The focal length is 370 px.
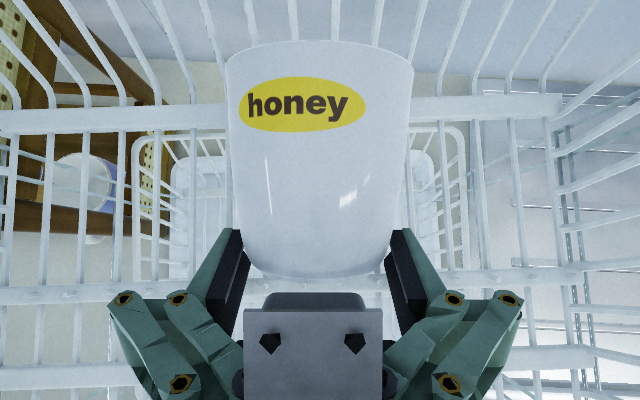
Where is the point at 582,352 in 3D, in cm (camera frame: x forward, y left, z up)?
(20.0, -14.3, -8.3)

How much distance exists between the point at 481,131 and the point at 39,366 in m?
0.595

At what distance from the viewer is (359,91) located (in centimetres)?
13.6

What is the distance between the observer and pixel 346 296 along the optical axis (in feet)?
0.278

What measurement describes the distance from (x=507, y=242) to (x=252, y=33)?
528mm

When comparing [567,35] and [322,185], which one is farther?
[567,35]

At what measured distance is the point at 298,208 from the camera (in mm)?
139

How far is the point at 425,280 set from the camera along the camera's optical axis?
0.479ft

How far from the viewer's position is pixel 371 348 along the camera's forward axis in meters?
0.071

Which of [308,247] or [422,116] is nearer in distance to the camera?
[308,247]

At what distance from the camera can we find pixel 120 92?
0.218m

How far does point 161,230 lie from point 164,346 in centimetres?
46.6

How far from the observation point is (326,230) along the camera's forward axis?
0.140 meters

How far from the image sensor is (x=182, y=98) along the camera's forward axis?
0.590m

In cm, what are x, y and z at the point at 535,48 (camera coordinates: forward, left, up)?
(51.5, -30.3, 21.3)

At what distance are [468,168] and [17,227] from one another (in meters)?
0.557

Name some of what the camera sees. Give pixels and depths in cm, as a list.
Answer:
- white mug (310, 199): 13.8 cm

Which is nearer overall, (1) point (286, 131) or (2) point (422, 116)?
(1) point (286, 131)
